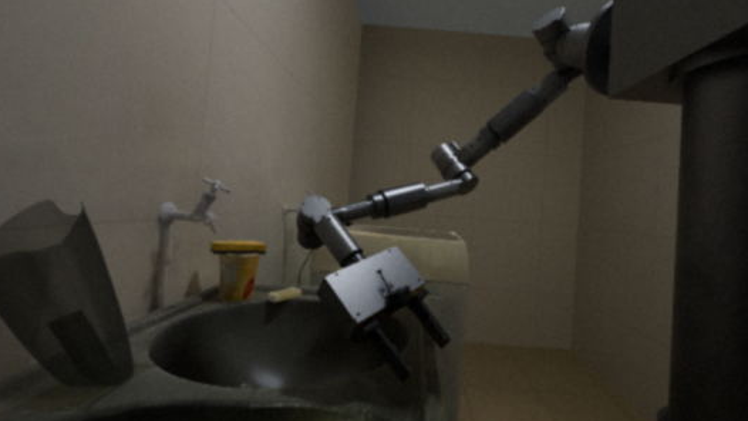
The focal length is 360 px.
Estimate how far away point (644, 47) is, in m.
0.46
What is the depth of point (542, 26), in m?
0.76
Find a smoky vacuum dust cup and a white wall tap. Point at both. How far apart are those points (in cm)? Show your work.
Smoky vacuum dust cup: pixel (68, 330), depth ≈ 45.7 cm
White wall tap: pixel (169, 209), depth ≈ 78.9 cm
Gap in the image plane ≈ 16.7 cm
Depth gap = 78.9 − 45.7 = 33.2 cm
Straight-line distance = √(gap in the image plane² + depth gap²) = √(16.7² + 33.2²) = 37.2 cm
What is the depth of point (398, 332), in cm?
83.3
